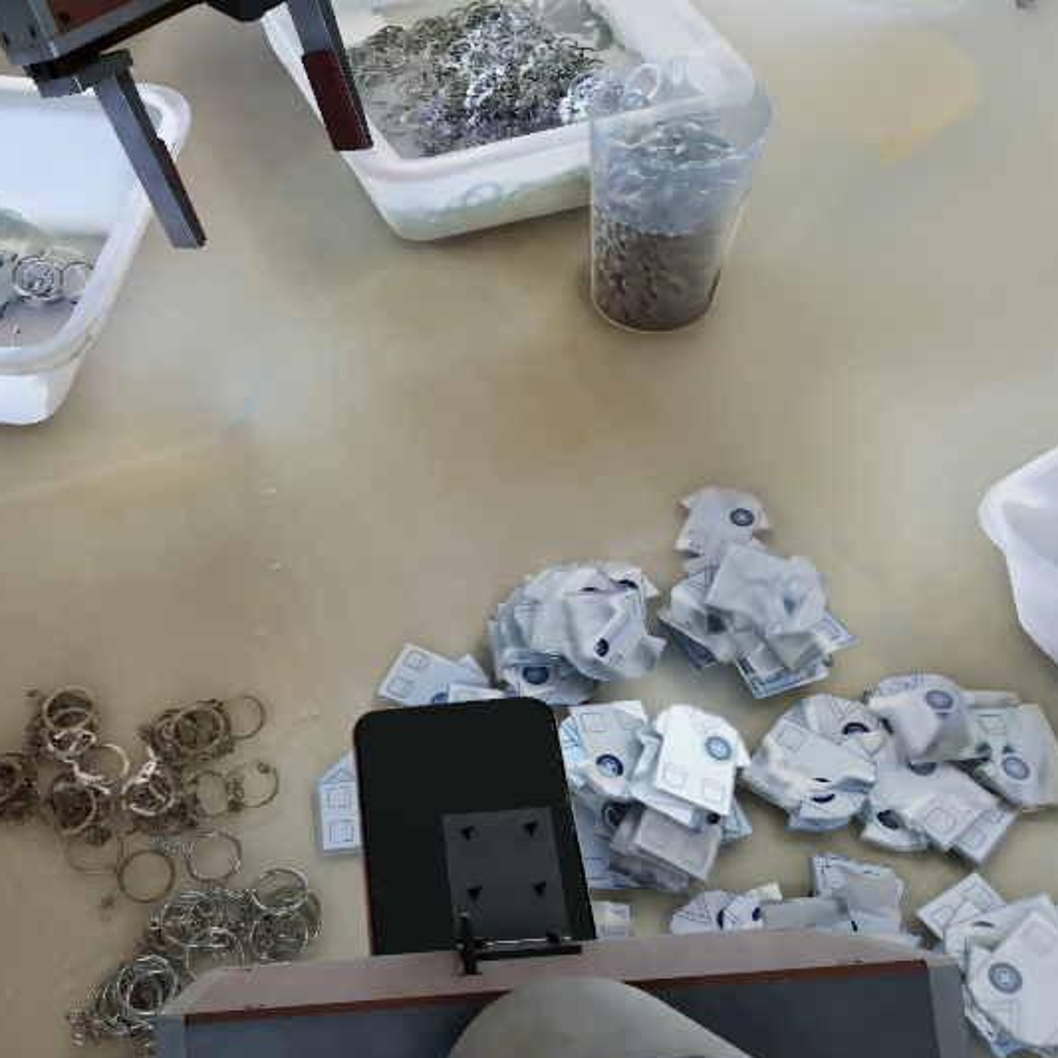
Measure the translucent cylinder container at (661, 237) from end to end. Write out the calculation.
Actual span ~ 14.7 cm
Endpoints: (680, 55), (680, 329)
Apparent span = 329 - 55 = 274 px
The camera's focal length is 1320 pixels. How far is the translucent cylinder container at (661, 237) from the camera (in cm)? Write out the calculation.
Depth = focal length * actual span / apparent span = 1320 * 14.7 / 274 = 70.8 cm
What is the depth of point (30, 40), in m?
0.48
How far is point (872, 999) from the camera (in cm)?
24.6
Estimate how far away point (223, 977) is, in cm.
30.7
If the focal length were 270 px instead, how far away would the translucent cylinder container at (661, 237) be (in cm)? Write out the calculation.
Depth = focal length * actual span / apparent span = 270 * 14.7 / 274 = 14.5 cm
